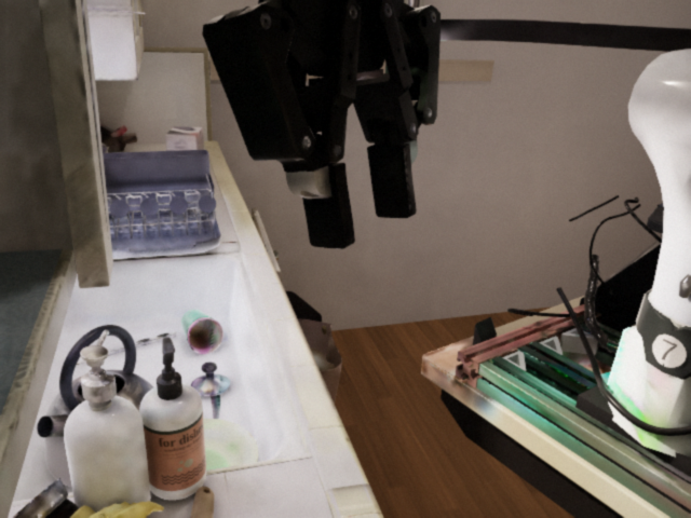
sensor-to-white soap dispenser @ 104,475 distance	62 centimeters
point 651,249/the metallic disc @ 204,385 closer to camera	point 651,249
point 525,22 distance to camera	81 centimeters
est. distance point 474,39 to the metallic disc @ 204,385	78 centimeters
